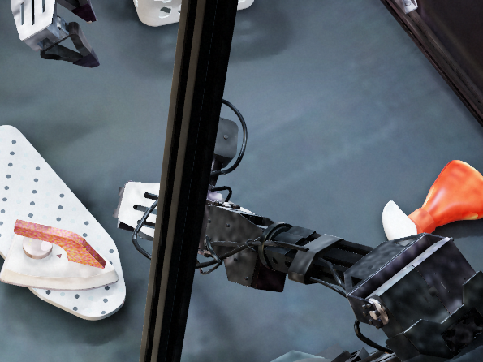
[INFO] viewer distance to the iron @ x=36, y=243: 2.0 m
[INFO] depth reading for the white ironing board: 2.1 m
